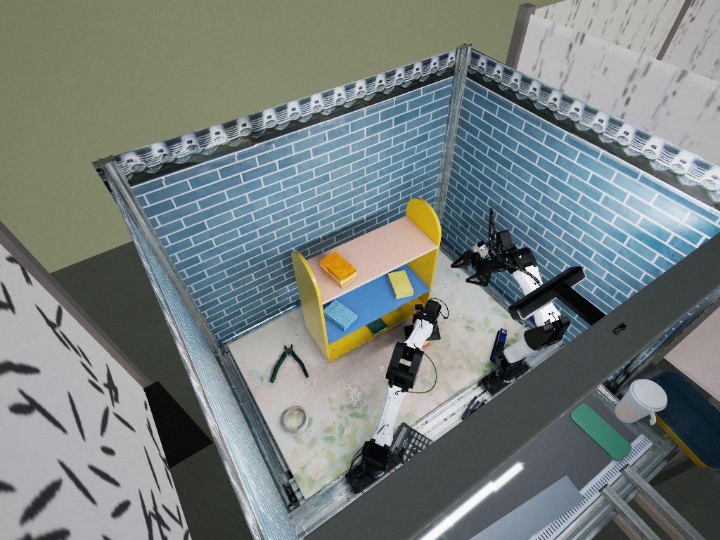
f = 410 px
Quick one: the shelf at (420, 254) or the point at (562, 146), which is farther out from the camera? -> the shelf at (420, 254)
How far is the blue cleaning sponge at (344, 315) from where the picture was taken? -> about 1.61 metres
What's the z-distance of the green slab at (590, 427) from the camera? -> about 1.46 metres
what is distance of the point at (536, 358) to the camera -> about 1.66 metres
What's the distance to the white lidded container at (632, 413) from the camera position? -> about 1.41 metres
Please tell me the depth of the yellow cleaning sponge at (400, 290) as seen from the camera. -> about 1.68 metres
